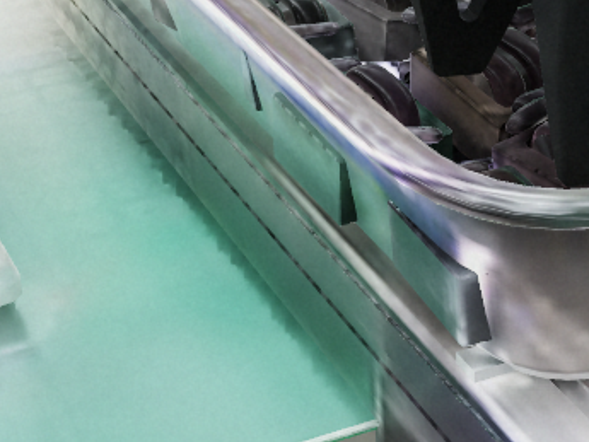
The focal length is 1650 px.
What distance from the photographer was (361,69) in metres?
0.450

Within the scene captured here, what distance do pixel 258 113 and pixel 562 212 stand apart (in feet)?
0.576

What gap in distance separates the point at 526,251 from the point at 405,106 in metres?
0.092

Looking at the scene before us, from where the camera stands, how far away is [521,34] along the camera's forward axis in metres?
0.463

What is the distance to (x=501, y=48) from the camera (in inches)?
18.18

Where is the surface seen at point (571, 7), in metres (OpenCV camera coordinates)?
(0.054, -0.042, 0.322)

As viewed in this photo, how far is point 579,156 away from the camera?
357mm

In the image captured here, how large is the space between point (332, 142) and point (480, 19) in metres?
0.052

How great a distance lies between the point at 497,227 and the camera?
0.355 meters

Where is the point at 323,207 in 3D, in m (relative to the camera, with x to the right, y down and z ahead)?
(0.008, -0.004, 0.441)

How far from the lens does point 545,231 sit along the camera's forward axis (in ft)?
1.146

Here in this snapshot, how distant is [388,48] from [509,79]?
2.33 inches

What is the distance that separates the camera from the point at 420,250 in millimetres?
387

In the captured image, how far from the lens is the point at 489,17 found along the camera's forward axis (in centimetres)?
40.8

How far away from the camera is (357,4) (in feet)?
1.660

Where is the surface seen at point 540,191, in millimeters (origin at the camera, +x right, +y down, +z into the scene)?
(51, -6, 339)
